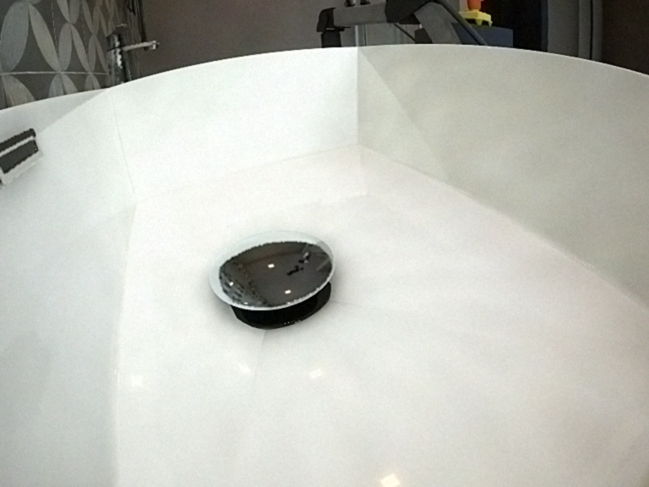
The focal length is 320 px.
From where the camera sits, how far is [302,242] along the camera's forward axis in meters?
0.18

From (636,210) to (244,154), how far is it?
1.138 feet

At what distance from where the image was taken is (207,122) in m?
0.32

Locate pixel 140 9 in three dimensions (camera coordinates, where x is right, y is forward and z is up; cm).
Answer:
(-77.1, 95.9, 98.0)

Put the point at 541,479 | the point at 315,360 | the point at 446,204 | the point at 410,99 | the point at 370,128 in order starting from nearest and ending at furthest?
the point at 541,479
the point at 315,360
the point at 446,204
the point at 410,99
the point at 370,128

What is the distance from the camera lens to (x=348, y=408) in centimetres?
10.9

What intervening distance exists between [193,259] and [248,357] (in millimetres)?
94

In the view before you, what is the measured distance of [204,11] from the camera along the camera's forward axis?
1.51 meters

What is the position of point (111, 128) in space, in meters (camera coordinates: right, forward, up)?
(-0.216, 0.267, 0.116)

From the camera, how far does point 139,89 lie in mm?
302

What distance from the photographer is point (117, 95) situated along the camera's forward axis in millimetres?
293

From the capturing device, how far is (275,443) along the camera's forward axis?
0.323 ft

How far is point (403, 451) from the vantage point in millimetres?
91

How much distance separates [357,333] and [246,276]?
0.198 ft

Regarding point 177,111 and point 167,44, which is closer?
point 177,111

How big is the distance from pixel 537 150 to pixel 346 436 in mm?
212
